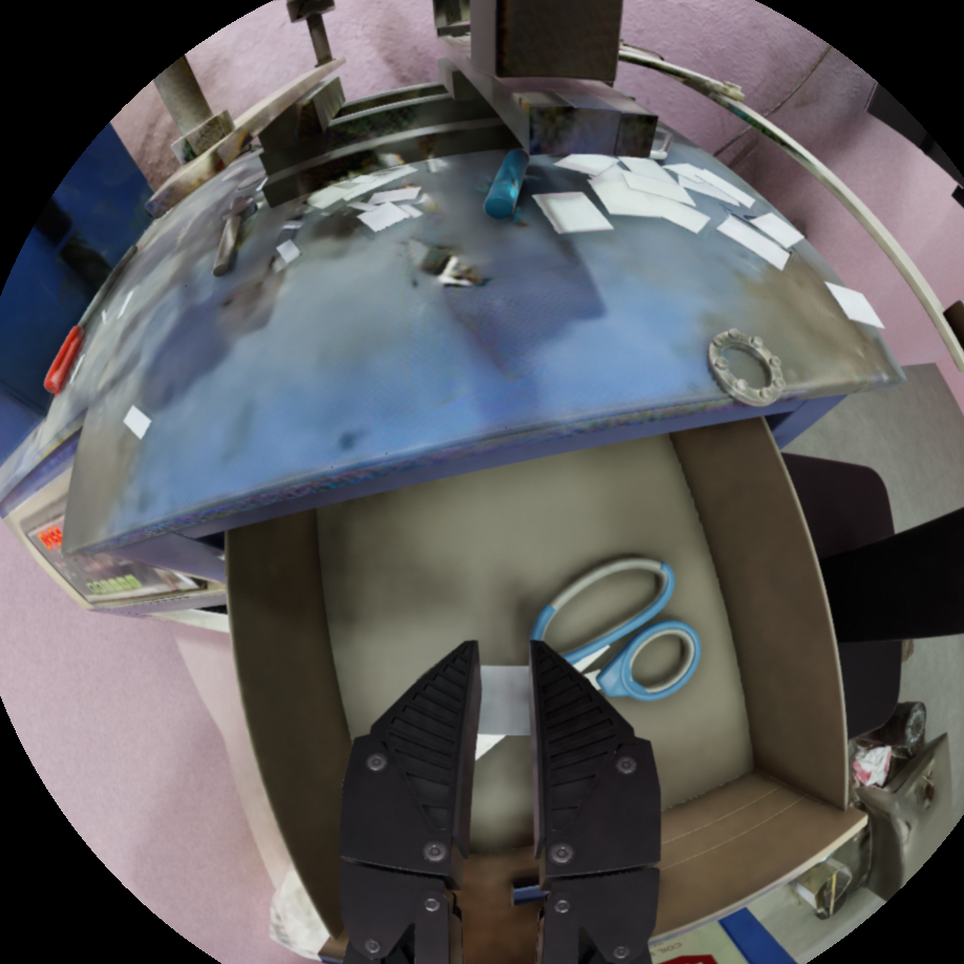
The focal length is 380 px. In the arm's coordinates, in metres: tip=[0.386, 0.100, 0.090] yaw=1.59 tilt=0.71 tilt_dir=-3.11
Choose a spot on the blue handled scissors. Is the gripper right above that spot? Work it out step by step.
Blue handled scissors: at (590, 648)
Spot straight below the gripper: (508, 653)
Error right in the image ~ 0.038 m
Error up in the image ~ 0.003 m
Image right, in the arm's axes = (cos(yaw), sin(yaw)) = (cos(1.59), sin(1.59)) = (-0.019, 1.000)
Image up, in the arm's axes = (-sin(yaw), cos(yaw)) = (-1.000, -0.019)
Move = error right * image right + error up * image up = 0.038 * (-0.019, 1.000) + 0.003 * (-1.000, -0.019) = (-0.004, 0.038) m
Goal = tip + move = (0.386, 0.100) + (-0.004, 0.038) = (0.382, 0.138) m
Length of the move = sqrt((-0.004)**2 + 0.038**2) = 0.038 m
Lined up (within 0.02 m)? 0.038 >= 0.02, so no
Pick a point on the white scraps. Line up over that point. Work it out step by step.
White scraps: at (383, 212)
Spot straight below the gripper: (508, 653)
Error right in the image ~ -0.041 m
Error up in the image ~ 0.142 m
Image right, in the arm's axes = (cos(yaw), sin(yaw)) = (cos(1.59), sin(1.59)) = (-0.019, 1.000)
Image up, in the arm's axes = (-sin(yaw), cos(yaw)) = (-1.000, -0.019)
Move = error right * image right + error up * image up = -0.041 * (-0.019, 1.000) + 0.142 * (-1.000, -0.019) = (-0.141, -0.044) m
Goal = tip + move = (0.386, 0.100) + (-0.141, -0.044) = (0.245, 0.056) m
Length of the move = sqrt((-0.141)**2 + (-0.044)**2) = 0.148 m
Lined up before moving (within 0.02 m)? 0.148 >= 0.02, so no
